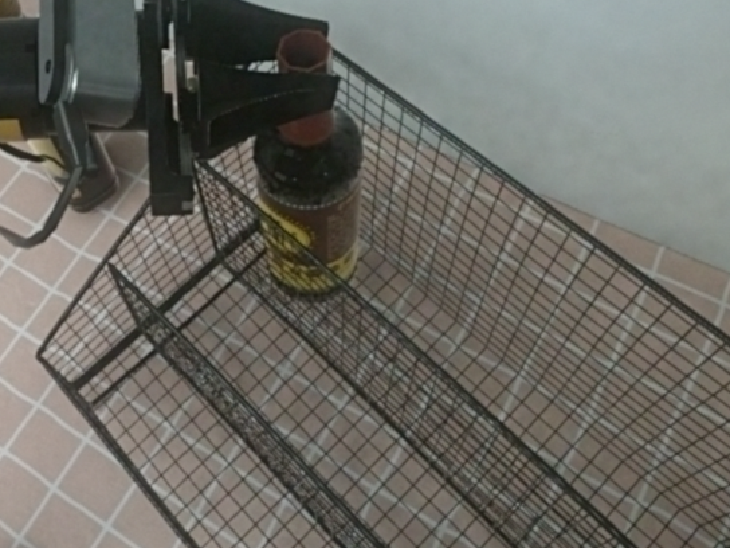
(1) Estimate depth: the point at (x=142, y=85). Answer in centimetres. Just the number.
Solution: 37.3
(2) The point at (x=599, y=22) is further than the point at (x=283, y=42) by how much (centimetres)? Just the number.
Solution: 11.2
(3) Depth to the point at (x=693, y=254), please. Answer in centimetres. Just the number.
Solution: 68.3
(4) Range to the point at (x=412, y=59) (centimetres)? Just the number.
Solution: 62.6
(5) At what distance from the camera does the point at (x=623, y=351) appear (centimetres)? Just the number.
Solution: 65.8
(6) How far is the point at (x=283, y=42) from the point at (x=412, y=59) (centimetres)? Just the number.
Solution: 23.4
